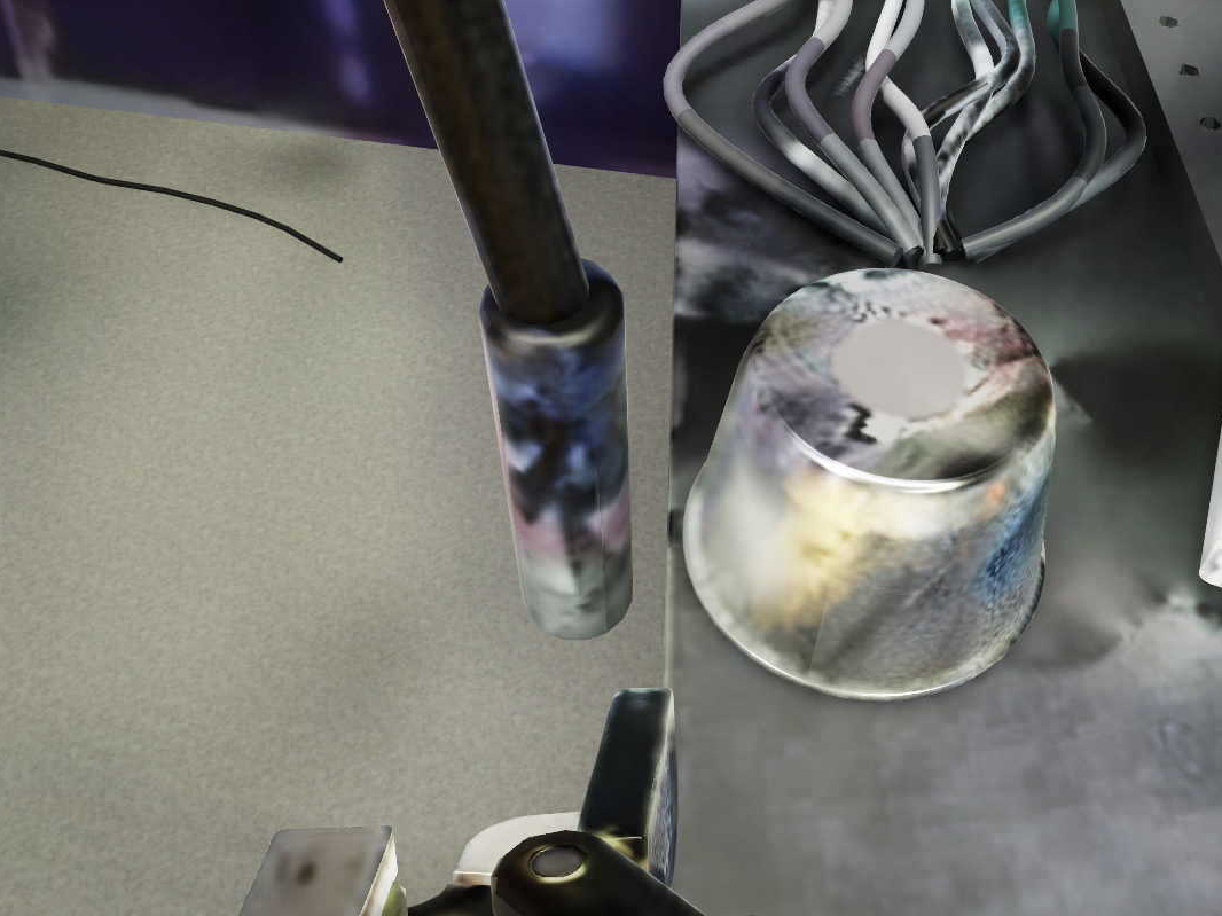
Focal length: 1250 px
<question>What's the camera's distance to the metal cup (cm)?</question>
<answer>21.9cm or so.</answer>
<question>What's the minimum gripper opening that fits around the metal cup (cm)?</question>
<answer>Close to 6.9cm.</answer>
